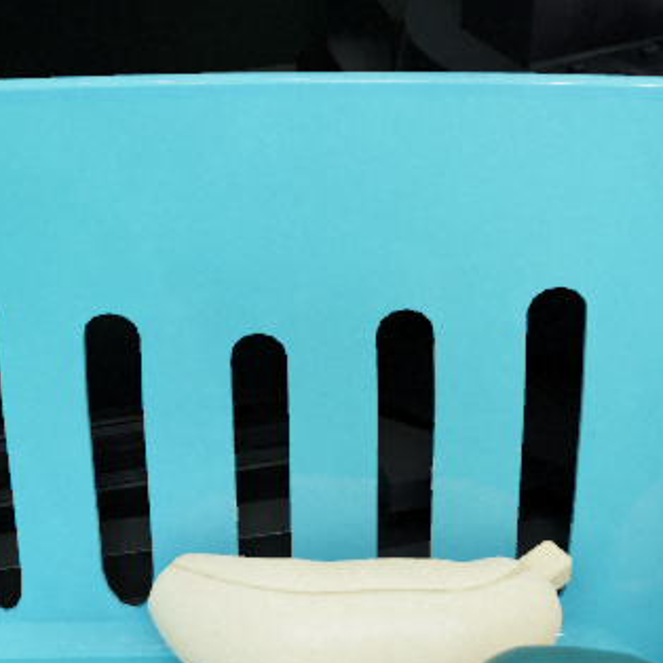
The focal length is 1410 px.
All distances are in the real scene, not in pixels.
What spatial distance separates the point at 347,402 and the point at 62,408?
0.06 meters

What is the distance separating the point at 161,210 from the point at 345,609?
9.3 centimetres

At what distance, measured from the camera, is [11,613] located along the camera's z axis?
1.098 ft

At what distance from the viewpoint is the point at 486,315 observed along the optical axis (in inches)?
12.08

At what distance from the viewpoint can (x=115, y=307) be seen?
12.16 inches

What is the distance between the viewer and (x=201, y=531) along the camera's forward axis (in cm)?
32.8

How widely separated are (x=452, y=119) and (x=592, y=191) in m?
0.03

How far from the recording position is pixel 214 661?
0.30 metres

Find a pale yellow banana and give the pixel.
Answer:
[296, 617]

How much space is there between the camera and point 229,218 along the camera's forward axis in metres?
0.30

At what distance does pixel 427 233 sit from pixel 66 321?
0.266 ft

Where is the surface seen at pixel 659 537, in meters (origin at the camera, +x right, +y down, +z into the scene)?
(0.073, 0.046, 0.314)

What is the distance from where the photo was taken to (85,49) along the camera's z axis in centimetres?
56.5

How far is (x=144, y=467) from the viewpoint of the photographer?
38.6 centimetres

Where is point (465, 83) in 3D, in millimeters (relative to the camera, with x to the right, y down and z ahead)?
(27, -50, 290)
